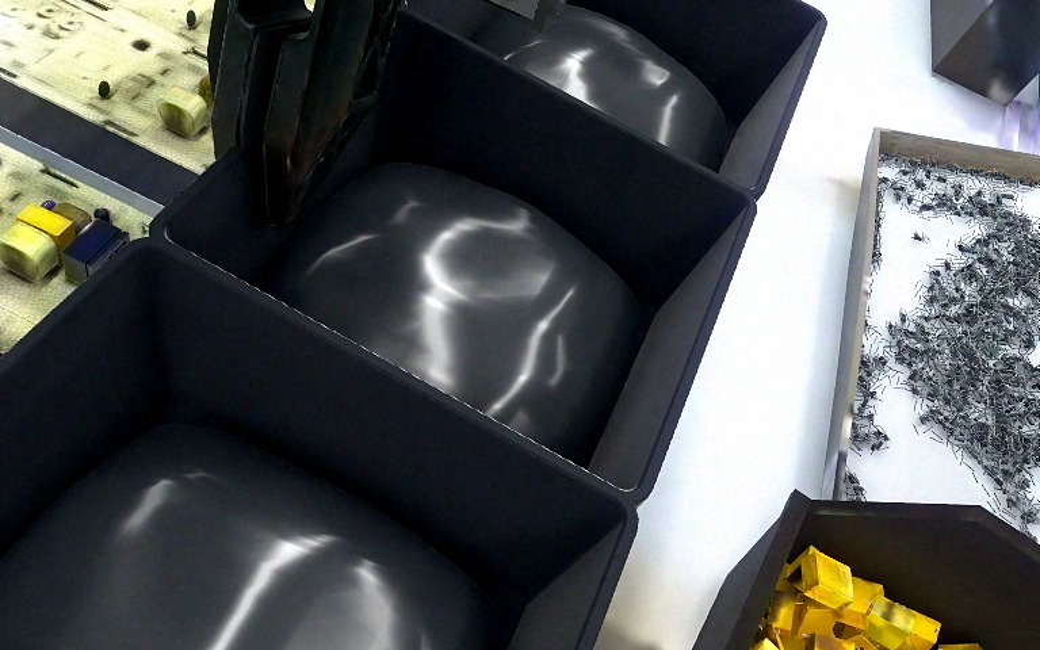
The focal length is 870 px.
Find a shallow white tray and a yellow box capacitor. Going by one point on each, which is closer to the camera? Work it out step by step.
Shallow white tray: pixel (916, 474), depth ~ 44.5 cm
Yellow box capacitor: pixel (825, 582), depth ~ 33.3 cm
Comparison: 33.3 < 44.5
Closer: yellow box capacitor
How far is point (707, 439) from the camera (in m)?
0.445
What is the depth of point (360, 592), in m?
0.184
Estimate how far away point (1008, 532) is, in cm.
30.8
